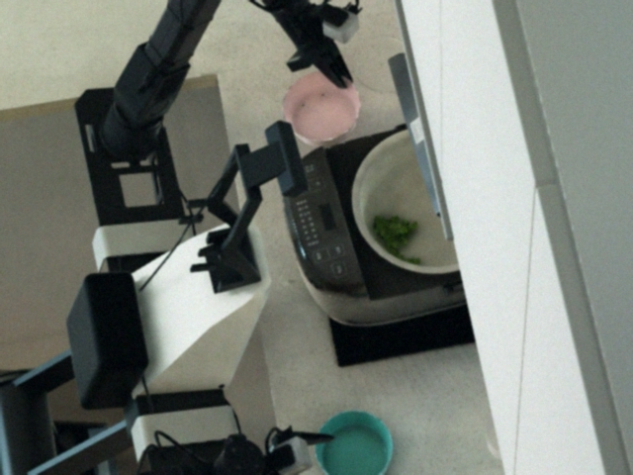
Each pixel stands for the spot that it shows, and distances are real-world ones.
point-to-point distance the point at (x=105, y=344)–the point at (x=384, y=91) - 0.64 m.
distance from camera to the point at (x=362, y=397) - 3.58 m.
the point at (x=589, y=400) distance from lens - 1.92 m.
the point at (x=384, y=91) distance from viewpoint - 3.79 m.
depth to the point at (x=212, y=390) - 3.57 m.
